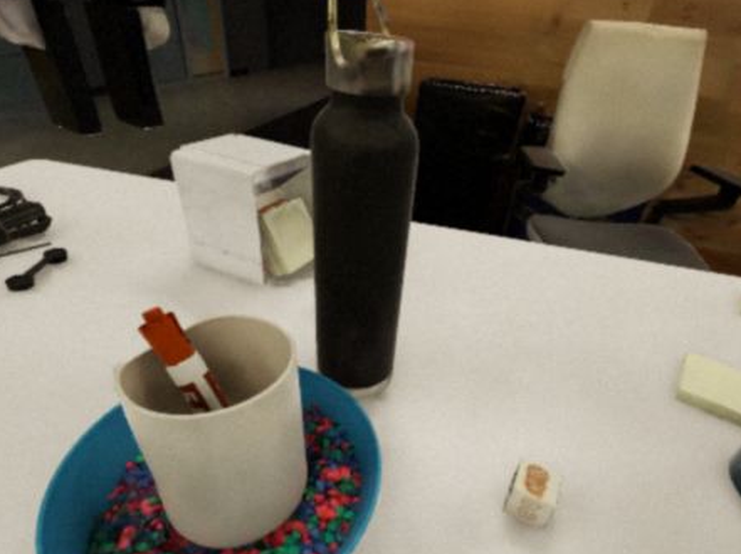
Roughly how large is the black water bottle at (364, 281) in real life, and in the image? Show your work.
Physical span ≈ 23.5 cm
Opposite edges: (364, 95), (364, 397)
Apparent span = 397 − 95 = 302 px
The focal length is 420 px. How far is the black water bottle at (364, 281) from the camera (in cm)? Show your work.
Depth = focal length × physical span / apparent span = 420 × 23.5 / 302 = 32.7 cm
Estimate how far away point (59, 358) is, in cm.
38.7
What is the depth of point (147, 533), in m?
0.227
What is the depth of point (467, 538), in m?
0.287
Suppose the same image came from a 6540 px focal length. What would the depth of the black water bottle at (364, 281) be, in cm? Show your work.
Depth = focal length × physical span / apparent span = 6540 × 23.5 / 302 = 508.9 cm
